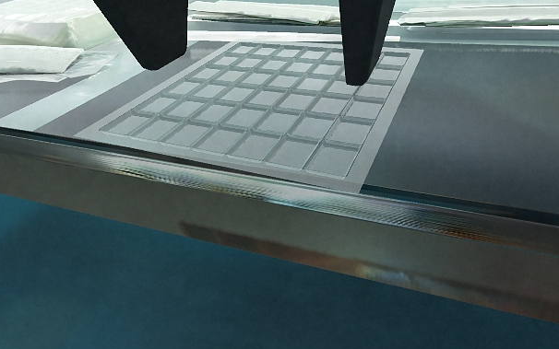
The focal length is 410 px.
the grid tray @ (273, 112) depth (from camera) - 35.4 centimetres.
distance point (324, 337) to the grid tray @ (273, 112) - 82.9 centimetres.
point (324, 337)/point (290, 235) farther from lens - Point (324, 337).
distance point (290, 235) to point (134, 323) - 93.2 centimetres.
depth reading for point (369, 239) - 30.4 centimetres.
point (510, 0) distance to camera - 61.9 centimetres.
